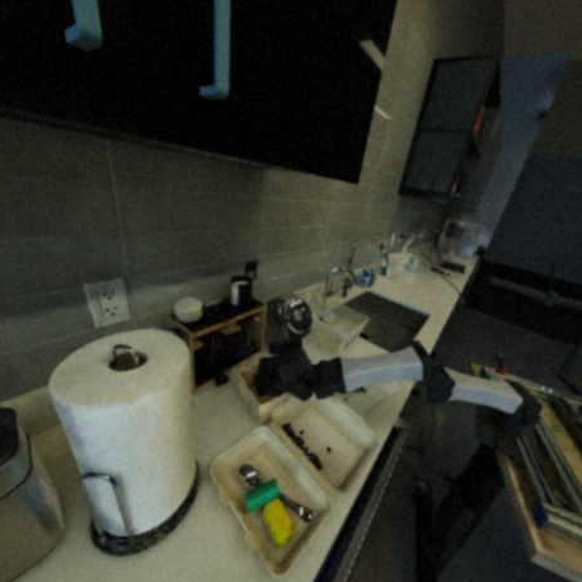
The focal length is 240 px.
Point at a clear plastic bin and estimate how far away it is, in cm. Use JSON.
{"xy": [328, 339], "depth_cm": 91.0}
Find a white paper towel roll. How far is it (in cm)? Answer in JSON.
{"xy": [149, 468], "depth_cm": 34.1}
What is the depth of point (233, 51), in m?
0.27
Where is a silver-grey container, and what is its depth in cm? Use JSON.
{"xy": [29, 524], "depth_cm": 33.5}
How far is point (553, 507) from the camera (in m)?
0.50
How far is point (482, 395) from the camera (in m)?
0.60
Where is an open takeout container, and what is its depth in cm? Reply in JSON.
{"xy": [361, 445], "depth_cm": 58.6}
